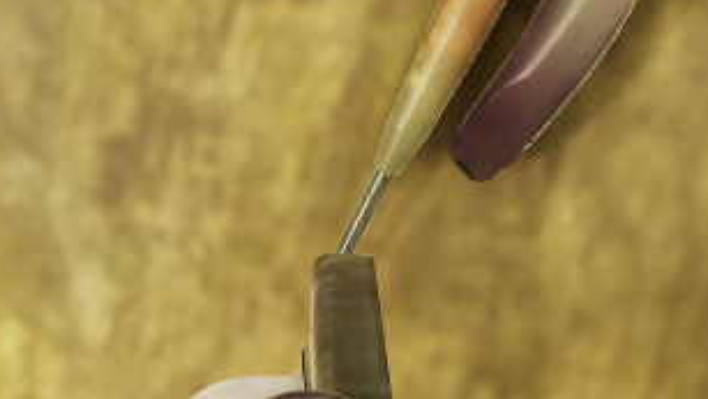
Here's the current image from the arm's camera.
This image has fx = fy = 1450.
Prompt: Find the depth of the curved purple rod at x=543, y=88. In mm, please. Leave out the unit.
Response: 217

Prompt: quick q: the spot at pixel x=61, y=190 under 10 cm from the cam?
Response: No

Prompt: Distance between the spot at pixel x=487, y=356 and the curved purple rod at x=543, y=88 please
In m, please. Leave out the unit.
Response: 0.053

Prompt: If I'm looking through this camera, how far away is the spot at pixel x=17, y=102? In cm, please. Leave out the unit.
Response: 23.7

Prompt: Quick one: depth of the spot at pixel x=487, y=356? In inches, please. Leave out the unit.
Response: 9.7

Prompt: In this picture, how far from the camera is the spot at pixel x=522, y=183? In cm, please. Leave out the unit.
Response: 23.7

